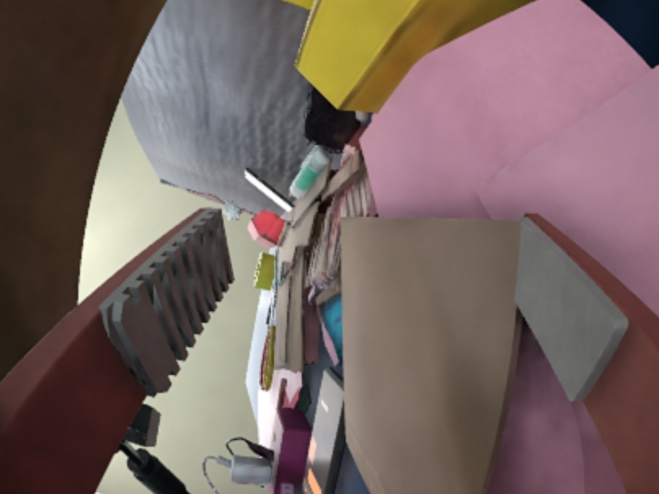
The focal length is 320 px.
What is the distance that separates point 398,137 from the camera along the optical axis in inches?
5.23

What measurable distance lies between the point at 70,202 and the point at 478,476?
0.248 m

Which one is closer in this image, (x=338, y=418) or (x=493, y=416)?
(x=493, y=416)

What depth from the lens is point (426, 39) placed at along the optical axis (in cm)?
14.3

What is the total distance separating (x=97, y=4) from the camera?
0.098 metres

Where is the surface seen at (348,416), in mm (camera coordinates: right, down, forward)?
(12, 137, 235)

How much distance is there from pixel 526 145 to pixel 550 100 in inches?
0.62

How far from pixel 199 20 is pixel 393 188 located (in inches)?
12.83

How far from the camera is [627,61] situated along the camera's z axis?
0.046 m

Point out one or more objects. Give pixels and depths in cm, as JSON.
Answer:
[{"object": "red paper polyhedron", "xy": [266, 232], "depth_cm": 75.7}, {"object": "thin white bar", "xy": [291, 206], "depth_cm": 71.3}, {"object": "brown cardboard sheet", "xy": [408, 315], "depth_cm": 12.4}, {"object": "phone", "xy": [325, 481], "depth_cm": 24.9}]

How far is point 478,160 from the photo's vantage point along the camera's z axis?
0.293ft

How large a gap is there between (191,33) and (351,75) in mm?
263

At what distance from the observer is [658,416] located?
2.1cm

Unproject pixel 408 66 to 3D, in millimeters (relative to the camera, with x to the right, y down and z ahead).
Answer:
(47, -111, 170)

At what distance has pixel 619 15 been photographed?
7.5 cm

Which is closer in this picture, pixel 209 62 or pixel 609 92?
pixel 609 92

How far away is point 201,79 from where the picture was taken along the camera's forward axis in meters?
0.417

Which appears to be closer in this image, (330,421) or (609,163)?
(609,163)
